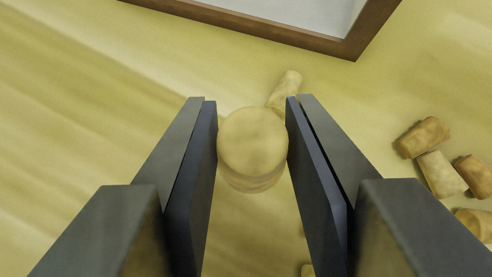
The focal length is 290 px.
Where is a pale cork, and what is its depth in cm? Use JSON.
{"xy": [450, 178], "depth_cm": 18.9}
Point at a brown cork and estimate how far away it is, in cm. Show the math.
Position in the image: (430, 134)
Opposite edges: (416, 125), (429, 149)
Apparent size = √((429 - 416)² + (149 - 125)²) = 27 px
Real size ≈ 1.9 cm
Depth = focal length × real size / apparent size = 290 × 1.9 / 27 = 20.4 cm
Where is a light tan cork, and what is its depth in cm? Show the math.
Position in the image: (262, 145)
Opposite edges: (216, 150), (287, 150)
Apparent size = 287 - 216 = 71 px
Real size ≈ 1.5 cm
Depth = focal length × real size / apparent size = 290 × 1.5 / 71 = 6.1 cm
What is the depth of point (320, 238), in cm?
4.1
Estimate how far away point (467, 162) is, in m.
0.196
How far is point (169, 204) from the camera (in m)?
0.038
